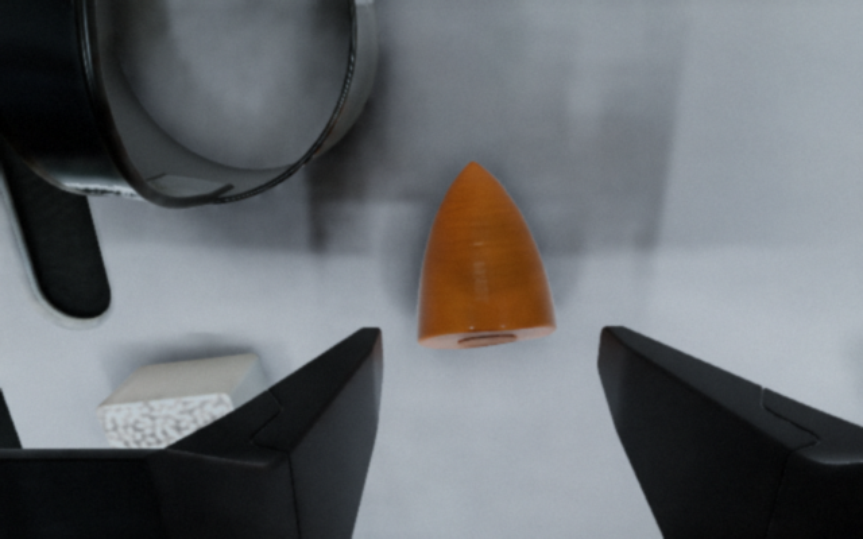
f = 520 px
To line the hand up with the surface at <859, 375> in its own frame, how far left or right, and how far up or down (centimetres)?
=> 11.0 to the right, 2.6 down
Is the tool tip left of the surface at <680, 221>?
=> Yes
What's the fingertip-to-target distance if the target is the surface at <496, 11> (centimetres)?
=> 7.6
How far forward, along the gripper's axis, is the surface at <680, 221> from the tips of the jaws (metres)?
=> 0.034
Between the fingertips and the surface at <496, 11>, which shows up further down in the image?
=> The fingertips
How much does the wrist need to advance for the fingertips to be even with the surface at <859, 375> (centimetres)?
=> 3.3
